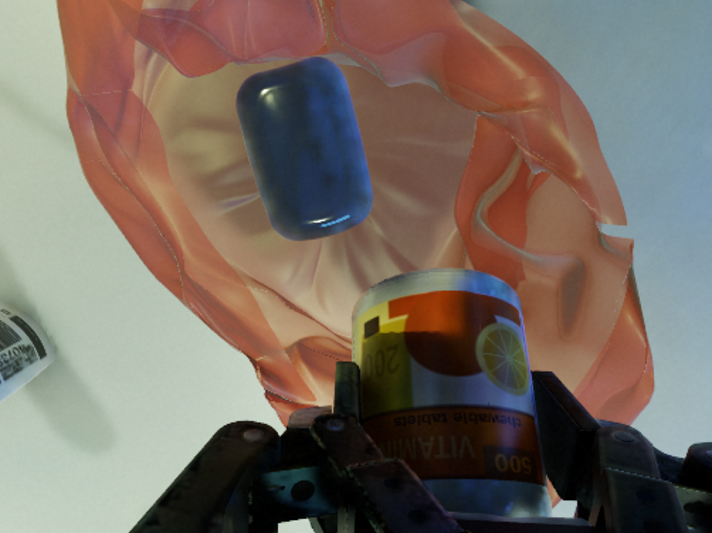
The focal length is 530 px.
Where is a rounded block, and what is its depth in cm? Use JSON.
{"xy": [285, 114], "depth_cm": 18.3}
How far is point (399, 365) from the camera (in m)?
0.146
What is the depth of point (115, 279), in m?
0.294
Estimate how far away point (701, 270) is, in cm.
31.0
